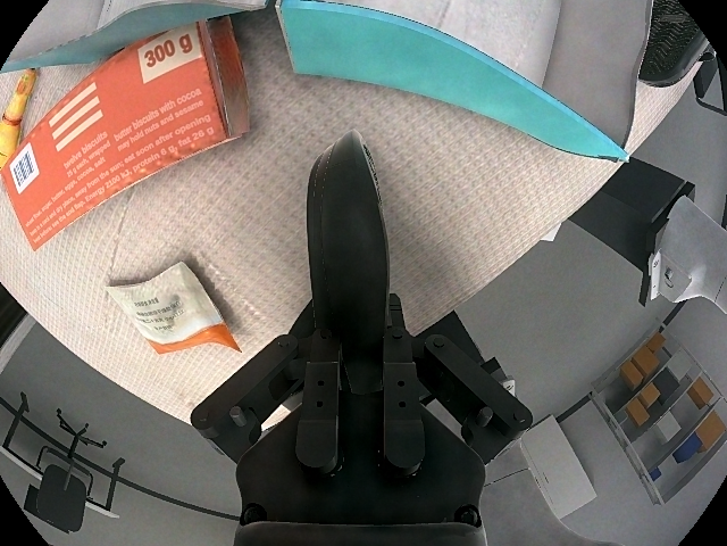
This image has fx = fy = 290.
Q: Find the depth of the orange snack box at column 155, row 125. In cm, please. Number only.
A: 11.6
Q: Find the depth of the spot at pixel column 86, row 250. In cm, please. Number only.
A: 18.4
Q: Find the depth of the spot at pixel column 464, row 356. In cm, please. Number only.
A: 11.3
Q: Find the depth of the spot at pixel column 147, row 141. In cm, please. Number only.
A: 12.0
